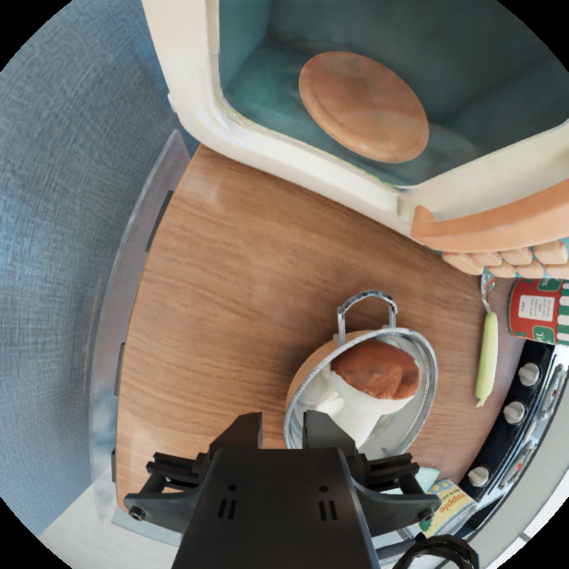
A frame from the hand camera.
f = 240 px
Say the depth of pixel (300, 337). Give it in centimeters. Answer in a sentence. The range from the camera to pixel (300, 337) is 13.7 cm.
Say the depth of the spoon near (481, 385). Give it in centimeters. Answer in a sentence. The range from the camera to the spoon near (481, 385) is 16.2 cm.
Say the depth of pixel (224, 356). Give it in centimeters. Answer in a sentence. The range from the camera to pixel (224, 356) is 12.9 cm.
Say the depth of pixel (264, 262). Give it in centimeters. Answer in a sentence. The range from the camera to pixel (264, 262) is 13.2 cm.
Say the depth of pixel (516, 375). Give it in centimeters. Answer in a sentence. The range from the camera to pixel (516, 375) is 18.7 cm.
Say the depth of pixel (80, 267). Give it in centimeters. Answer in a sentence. The range from the camera to pixel (80, 267) is 13.6 cm.
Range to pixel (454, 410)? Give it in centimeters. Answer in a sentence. Pixel (454, 410) is at a depth of 16.9 cm.
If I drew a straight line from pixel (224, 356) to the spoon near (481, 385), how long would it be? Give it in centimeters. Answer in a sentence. The estimated distance from the spoon near (481, 385) to pixel (224, 356) is 22.6 cm.
